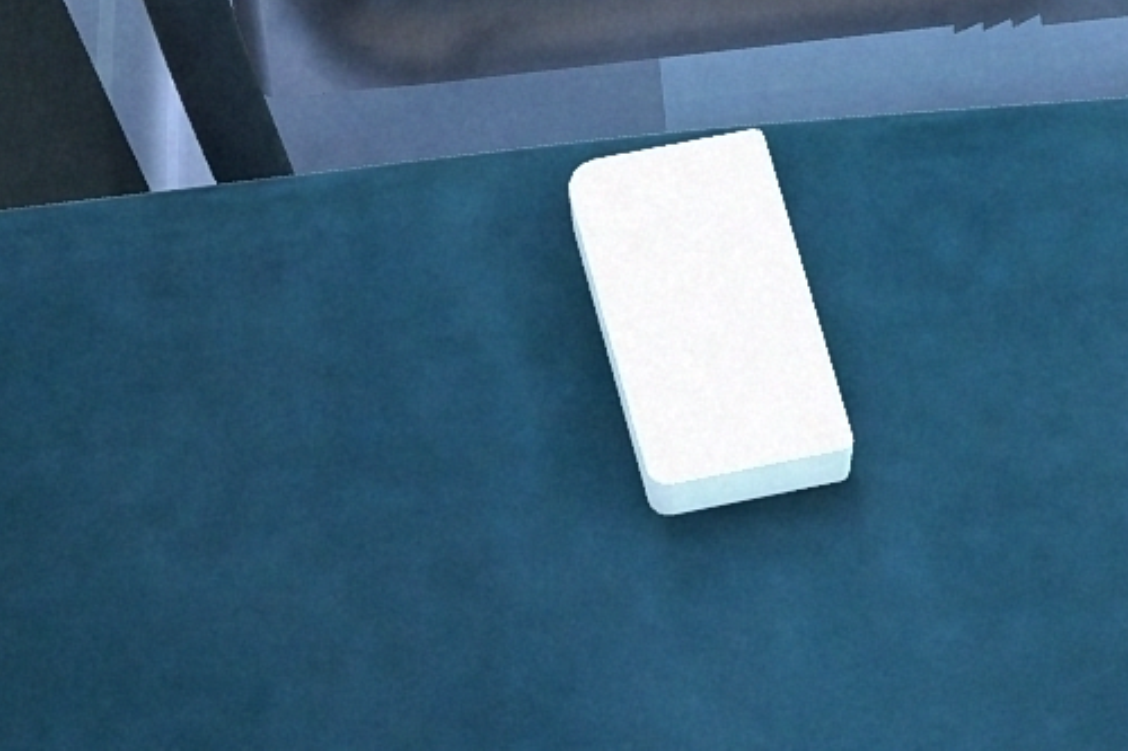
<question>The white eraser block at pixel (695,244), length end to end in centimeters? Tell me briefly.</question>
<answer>Best guess, 6 centimeters.</answer>
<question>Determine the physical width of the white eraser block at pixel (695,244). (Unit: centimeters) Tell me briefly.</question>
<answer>Around 3 centimeters, I'd say.</answer>
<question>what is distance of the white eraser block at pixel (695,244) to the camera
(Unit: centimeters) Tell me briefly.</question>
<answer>Its depth is about 29 centimeters.</answer>
